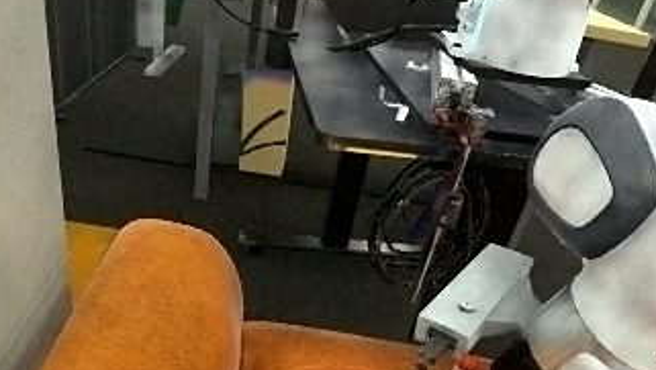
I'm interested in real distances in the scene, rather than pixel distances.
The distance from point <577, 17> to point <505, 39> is 0.091 metres.
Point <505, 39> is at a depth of 0.804 metres.
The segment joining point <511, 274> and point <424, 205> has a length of 1.903 metres.
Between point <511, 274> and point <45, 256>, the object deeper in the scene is point <45, 256>.
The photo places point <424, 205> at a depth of 2.332 metres.
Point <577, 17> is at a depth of 0.808 metres.
